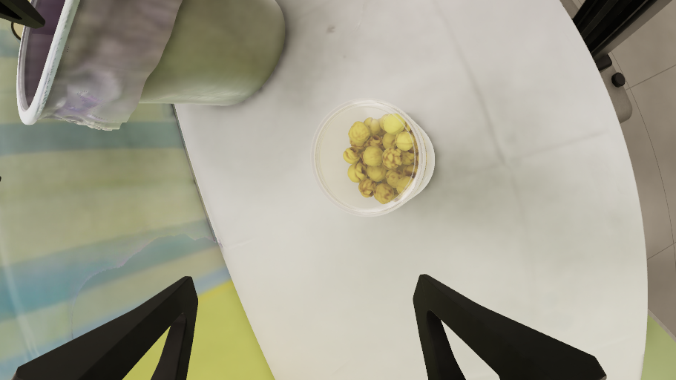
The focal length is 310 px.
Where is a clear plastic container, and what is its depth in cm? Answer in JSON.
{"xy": [353, 168], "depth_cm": 24.8}
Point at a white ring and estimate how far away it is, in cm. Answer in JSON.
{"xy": [25, 115], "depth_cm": 19.8}
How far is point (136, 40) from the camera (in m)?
0.19
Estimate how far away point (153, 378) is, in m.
0.09
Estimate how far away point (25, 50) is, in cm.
23.1
